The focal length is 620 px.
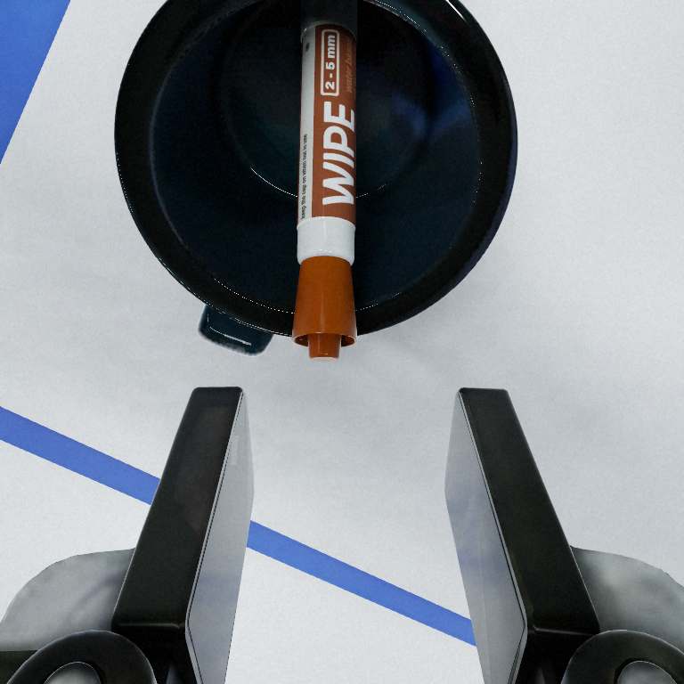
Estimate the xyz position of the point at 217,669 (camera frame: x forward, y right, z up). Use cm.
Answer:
(6.9, -1.4, -3.7)

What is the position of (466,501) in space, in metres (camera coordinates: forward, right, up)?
(0.082, 0.016, -0.021)

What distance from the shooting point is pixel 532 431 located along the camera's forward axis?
13.29 inches

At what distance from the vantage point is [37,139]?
0.248 m

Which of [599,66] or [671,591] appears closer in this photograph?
[671,591]

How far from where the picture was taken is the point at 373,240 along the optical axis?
21.6 cm

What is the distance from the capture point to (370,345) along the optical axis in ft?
1.000

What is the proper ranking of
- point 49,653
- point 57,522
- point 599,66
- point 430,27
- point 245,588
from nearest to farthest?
point 49,653, point 430,27, point 599,66, point 57,522, point 245,588

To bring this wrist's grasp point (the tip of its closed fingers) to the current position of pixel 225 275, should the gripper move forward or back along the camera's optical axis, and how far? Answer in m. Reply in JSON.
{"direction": "forward", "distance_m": 0.089}

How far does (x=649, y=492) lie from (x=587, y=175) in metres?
0.207

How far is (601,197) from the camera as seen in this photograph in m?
0.262

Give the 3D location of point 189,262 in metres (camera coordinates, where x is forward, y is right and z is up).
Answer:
(0.176, -0.043, 0.023)

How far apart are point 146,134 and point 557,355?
227 millimetres

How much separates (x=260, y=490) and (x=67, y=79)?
234 mm

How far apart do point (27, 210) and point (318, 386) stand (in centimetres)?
15.6

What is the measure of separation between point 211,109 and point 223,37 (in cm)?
2.4

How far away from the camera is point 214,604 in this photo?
0.068 metres

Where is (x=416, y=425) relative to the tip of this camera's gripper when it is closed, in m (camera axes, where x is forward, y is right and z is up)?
(0.242, 0.039, -0.031)

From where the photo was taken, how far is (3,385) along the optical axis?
0.319 metres

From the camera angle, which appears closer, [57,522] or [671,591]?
[671,591]

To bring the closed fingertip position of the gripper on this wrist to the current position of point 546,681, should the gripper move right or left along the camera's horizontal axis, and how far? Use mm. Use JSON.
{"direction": "right", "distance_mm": 17}

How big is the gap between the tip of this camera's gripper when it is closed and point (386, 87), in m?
0.169

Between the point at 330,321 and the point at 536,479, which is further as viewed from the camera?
the point at 330,321

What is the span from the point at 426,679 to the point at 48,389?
1.196ft

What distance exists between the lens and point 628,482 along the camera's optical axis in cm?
36.0

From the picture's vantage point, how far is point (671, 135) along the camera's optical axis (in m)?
0.247

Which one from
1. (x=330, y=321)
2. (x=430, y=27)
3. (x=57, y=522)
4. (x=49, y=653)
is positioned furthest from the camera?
(x=57, y=522)
